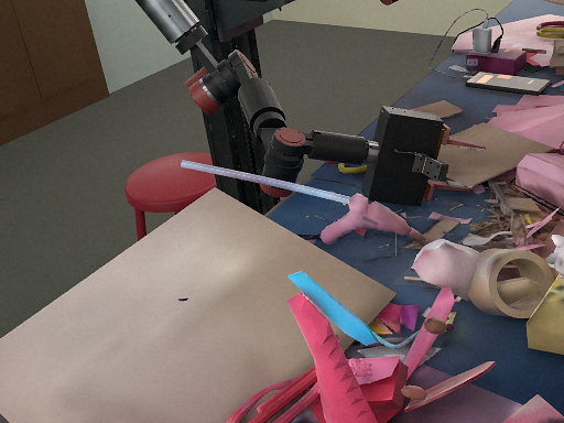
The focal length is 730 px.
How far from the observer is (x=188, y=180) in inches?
88.13

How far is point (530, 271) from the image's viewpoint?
90.7 centimetres

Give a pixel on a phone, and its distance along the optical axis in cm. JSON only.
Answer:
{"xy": [513, 82], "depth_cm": 152.0}

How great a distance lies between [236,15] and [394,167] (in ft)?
2.131

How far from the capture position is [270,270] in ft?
3.125

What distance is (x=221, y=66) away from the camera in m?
1.296

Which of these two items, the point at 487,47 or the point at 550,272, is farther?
the point at 487,47

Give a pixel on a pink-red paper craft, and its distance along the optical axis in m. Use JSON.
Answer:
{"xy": [391, 383], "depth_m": 0.714}

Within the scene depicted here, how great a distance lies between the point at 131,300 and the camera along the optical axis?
90.6 centimetres

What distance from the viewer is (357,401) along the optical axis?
25.26 inches

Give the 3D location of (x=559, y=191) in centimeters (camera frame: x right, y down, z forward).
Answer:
(40.0, -2.9, 105.8)

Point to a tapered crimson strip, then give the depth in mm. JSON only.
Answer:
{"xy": [337, 396], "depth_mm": 643}

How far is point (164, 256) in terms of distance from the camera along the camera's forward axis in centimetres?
96.5

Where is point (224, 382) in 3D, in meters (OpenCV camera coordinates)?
(-0.065, 0.192, 0.820)

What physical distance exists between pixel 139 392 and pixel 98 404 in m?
0.045

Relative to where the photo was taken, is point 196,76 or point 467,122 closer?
point 196,76

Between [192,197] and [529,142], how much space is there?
1152 millimetres

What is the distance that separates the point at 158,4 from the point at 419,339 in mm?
744

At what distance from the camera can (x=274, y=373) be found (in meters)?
0.832

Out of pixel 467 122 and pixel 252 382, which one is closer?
pixel 252 382
